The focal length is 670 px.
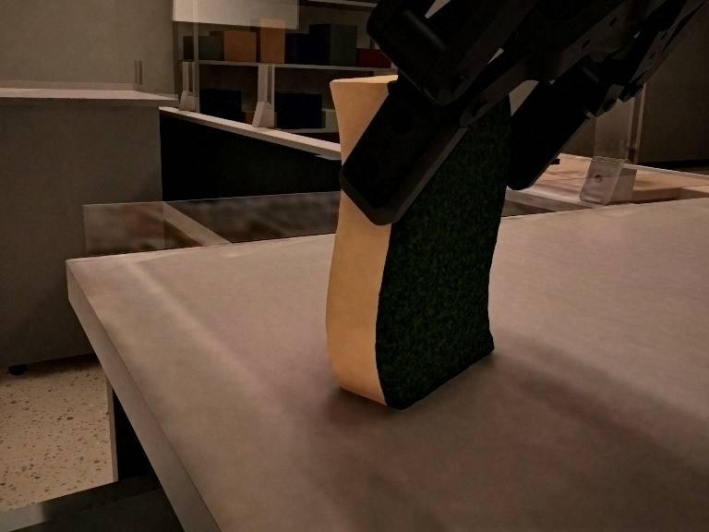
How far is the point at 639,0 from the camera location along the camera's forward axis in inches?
6.37

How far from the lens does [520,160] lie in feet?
0.84

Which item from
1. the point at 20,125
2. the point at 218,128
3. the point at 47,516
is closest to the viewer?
the point at 47,516

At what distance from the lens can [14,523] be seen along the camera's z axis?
35.4 centimetres

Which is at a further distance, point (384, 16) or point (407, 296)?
point (407, 296)

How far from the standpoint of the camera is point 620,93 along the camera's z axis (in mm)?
249

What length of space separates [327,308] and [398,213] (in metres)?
0.05

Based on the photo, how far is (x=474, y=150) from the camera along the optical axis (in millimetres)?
229

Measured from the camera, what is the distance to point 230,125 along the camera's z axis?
1.95 m

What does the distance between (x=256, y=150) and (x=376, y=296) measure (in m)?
1.72

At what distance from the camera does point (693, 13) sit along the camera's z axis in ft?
0.74

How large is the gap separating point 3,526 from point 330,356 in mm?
238

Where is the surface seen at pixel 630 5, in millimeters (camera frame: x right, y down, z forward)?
(67, -63, 163)

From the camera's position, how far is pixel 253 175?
1912mm

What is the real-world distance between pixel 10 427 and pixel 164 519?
168.5cm

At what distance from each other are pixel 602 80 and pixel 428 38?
109mm

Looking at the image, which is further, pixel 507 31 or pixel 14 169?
pixel 14 169

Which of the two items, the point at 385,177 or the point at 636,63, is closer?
the point at 385,177

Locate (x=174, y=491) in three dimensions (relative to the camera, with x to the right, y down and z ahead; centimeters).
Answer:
(-5.4, 6.8, 20.2)

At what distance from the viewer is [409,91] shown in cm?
16.5

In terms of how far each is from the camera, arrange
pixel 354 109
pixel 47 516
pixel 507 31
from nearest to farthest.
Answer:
1. pixel 507 31
2. pixel 354 109
3. pixel 47 516

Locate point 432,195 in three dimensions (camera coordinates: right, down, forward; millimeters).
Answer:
(25, -22, 213)

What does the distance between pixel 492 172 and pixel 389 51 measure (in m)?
0.11
